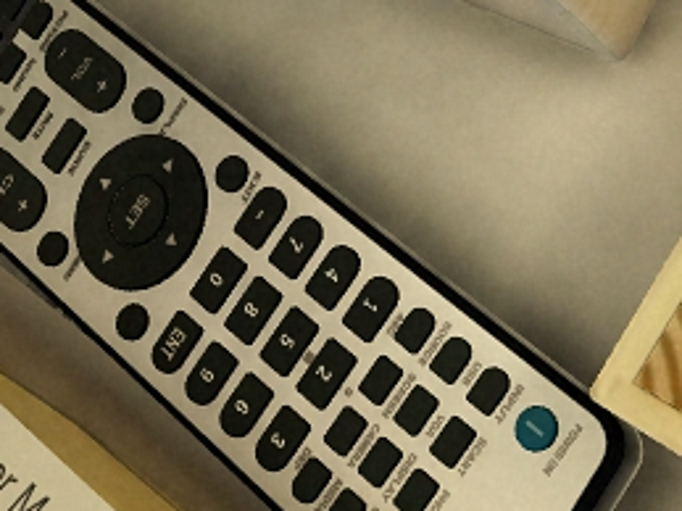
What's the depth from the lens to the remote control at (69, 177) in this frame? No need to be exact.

About 28 cm.

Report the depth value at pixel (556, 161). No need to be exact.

About 25 cm.

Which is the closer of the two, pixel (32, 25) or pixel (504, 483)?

Pixel (504, 483).

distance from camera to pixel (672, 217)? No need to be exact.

About 24 cm.

